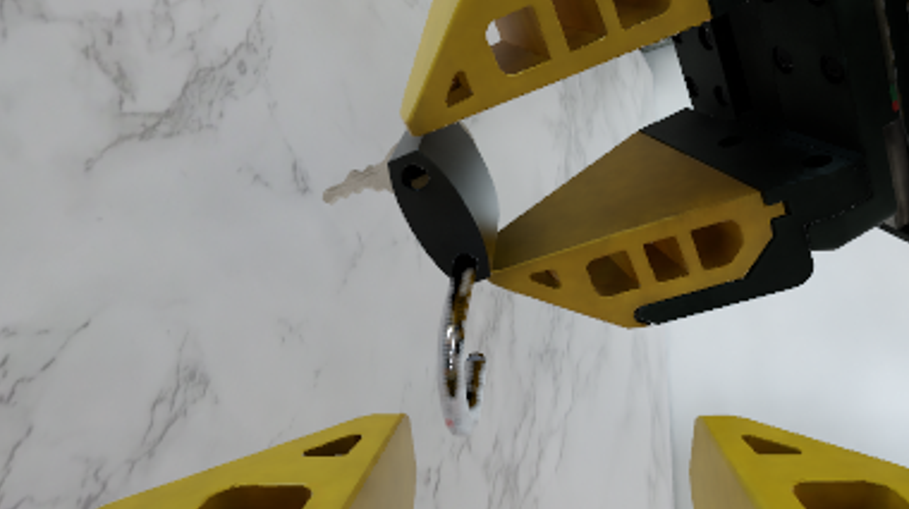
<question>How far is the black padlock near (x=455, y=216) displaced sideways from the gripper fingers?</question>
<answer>Left 19 mm.</answer>
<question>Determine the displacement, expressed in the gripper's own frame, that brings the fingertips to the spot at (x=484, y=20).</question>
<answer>Left 12 mm, up 48 mm and forward 51 mm.</answer>
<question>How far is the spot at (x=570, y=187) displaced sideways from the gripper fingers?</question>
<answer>Right 6 mm.</answer>
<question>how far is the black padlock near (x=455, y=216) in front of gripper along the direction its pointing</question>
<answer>47 mm.</answer>
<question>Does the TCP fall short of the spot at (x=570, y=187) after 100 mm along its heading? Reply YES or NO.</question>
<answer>NO.</answer>
